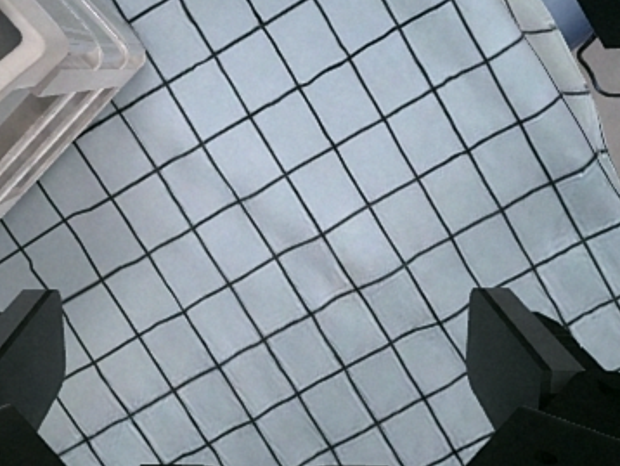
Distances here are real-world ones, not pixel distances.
I'm wondering how far the point at (374, 444) is from the point at (26, 203).
=> The distance is about 306mm.
I'm wondering how far the point at (179, 165) is from the point at (135, 444).
=> The distance is about 211mm.
I'm wondering how far the point at (208, 127) is from the point at (444, 104).
=> The distance is about 161mm.
From the camera's point of view, is the point at (26, 203) more than 310mm away?
=> yep
Work out how far the point at (465, 234) is from the camera's viewpoint.
=> The camera is 496mm from the point at (465, 234).
Depth reading at the point at (135, 444)?
=> Somewhere near 516mm.
please estimate depth for the point at (444, 104)
=> The point at (444, 104) sits about 473mm away.
